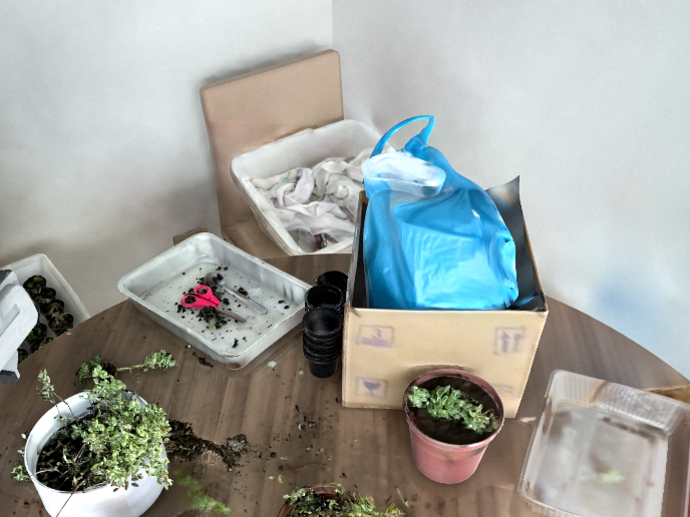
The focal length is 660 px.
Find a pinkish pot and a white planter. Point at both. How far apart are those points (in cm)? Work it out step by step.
Pinkish pot: pixel (464, 412), depth ≈ 84.4 cm
White planter: pixel (114, 461), depth ≈ 80.3 cm
Gap in the image plane ≈ 43.7 cm
Depth gap = 84.4 - 80.3 = 4.1 cm
Total distance = sqrt(gap in the image plane^2 + depth gap^2) = sqrt(43.7^2 + 4.1^2) = 43.9 cm
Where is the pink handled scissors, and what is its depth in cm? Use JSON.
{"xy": [230, 314], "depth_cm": 115.2}
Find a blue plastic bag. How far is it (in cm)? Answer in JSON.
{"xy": [410, 222], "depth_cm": 87.2}
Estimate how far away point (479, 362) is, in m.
0.898
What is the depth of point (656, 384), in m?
0.997
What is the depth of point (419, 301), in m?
0.870
